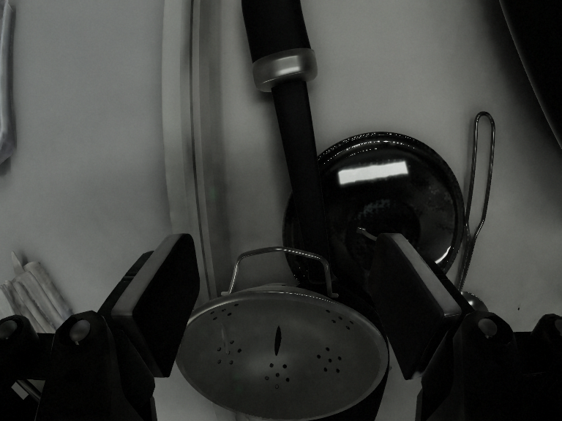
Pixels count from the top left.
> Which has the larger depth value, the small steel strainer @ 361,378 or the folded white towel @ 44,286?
the folded white towel
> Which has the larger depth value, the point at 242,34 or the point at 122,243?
the point at 122,243
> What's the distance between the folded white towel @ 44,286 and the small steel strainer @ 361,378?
238mm
